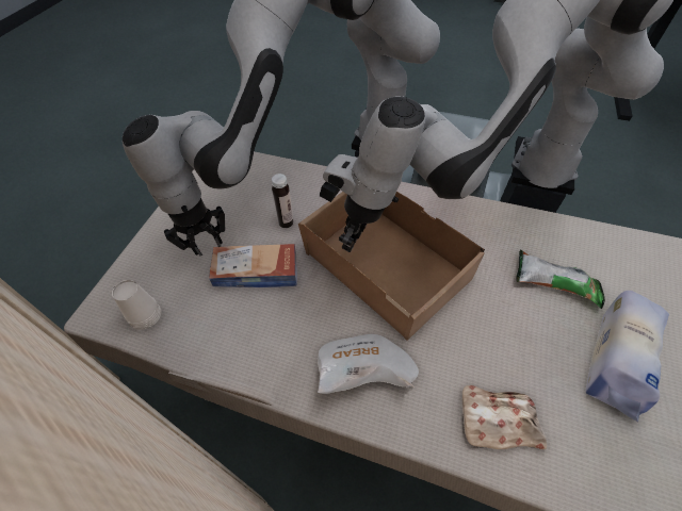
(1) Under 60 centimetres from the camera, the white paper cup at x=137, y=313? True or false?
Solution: False
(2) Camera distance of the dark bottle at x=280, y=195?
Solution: 100.5 centimetres
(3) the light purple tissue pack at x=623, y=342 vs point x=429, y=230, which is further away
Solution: Point x=429, y=230
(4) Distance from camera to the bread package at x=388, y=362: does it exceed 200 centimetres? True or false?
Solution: False
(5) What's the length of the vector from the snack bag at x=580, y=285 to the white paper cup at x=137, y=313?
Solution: 99.7 centimetres
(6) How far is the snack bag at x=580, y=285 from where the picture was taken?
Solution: 94.3 centimetres
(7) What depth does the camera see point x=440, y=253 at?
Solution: 104.1 centimetres
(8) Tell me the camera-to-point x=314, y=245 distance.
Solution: 98.7 centimetres
